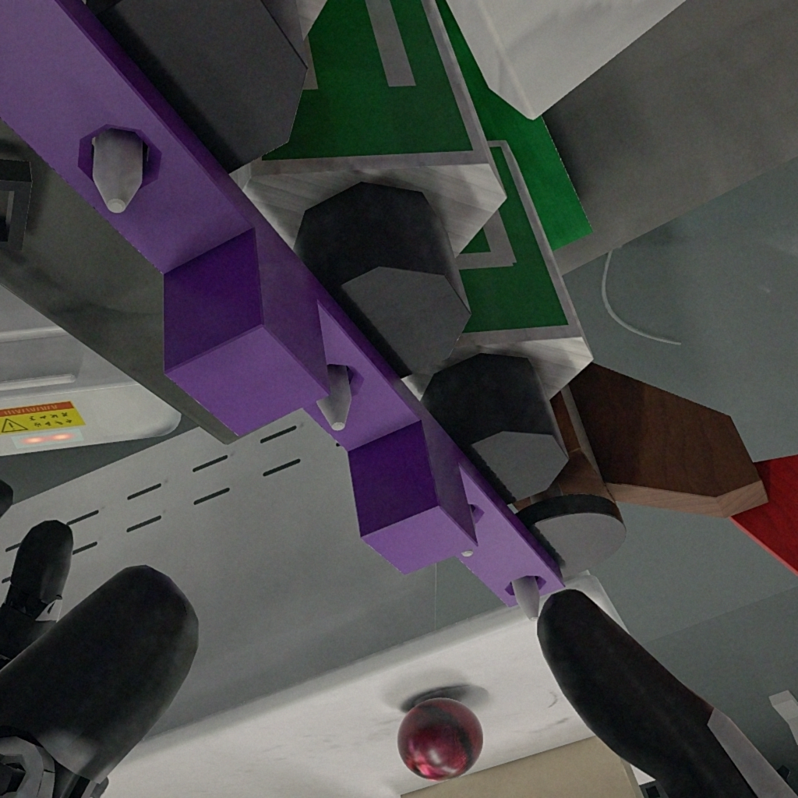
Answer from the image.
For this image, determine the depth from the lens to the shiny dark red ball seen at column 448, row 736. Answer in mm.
Around 754 millimetres
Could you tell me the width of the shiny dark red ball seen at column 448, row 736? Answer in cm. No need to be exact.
Around 7 centimetres
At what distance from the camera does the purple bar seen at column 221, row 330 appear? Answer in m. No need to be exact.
Around 0.12 metres
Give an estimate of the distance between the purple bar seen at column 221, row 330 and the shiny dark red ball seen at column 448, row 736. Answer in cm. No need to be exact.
Around 69 centimetres
